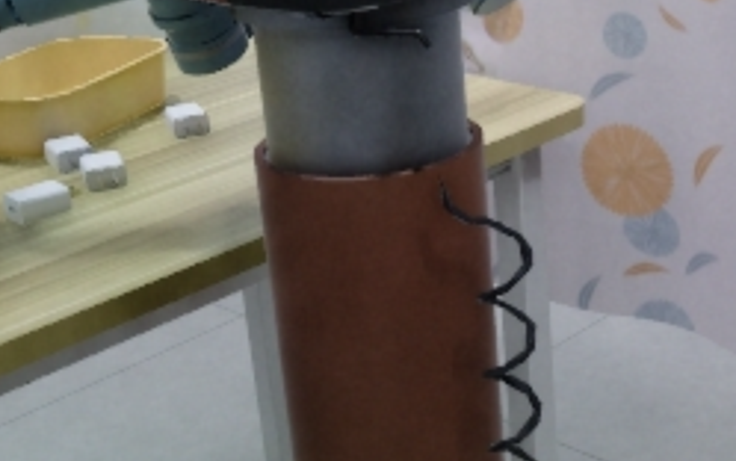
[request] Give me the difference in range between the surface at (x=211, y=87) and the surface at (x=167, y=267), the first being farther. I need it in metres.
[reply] 0.49
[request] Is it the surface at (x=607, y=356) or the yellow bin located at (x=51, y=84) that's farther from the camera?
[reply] surface at (x=607, y=356)
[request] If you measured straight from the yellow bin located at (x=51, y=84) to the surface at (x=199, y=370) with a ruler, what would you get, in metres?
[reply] 1.08
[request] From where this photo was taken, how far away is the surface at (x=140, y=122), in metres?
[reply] 1.46
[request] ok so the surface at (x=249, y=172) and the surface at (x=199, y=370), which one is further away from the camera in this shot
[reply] surface at (x=199, y=370)
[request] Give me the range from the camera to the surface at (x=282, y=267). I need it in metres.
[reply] 0.91
